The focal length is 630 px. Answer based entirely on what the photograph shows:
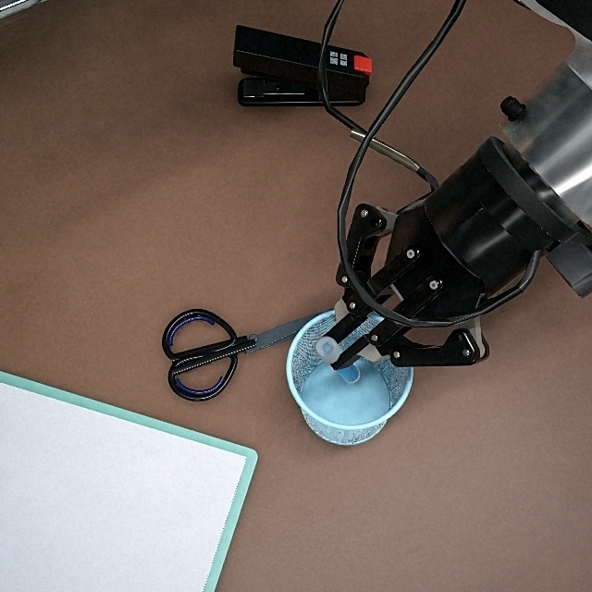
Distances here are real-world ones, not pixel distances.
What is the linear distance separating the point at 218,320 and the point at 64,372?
0.492 ft

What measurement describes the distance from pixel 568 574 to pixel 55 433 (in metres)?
0.442

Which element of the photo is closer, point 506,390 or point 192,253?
point 506,390

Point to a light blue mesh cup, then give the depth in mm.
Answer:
(342,409), 557 mm

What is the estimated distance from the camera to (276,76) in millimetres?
664

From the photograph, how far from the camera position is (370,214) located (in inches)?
16.71

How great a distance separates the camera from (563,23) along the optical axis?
30.2 centimetres

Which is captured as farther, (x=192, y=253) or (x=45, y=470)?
(x=192, y=253)

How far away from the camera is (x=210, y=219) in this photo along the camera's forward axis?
25.40 inches

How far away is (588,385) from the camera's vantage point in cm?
55.9

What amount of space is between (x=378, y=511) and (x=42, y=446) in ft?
0.970

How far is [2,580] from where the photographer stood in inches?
20.03

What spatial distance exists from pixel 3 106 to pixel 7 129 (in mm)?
35

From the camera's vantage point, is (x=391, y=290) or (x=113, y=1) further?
(x=113, y=1)

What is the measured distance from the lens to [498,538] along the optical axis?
0.512m

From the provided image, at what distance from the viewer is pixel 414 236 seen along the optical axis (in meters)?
0.409

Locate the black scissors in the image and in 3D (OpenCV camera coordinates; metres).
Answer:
[262, 340], at (-0.031, 0.042, 0.585)

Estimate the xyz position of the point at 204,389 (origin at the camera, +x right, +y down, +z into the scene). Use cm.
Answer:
(-8.2, 8.4, 56.6)

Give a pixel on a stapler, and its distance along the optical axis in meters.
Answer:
[257,55], 0.631 meters

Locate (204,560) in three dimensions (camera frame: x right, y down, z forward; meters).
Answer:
(-0.073, 0.213, 0.509)
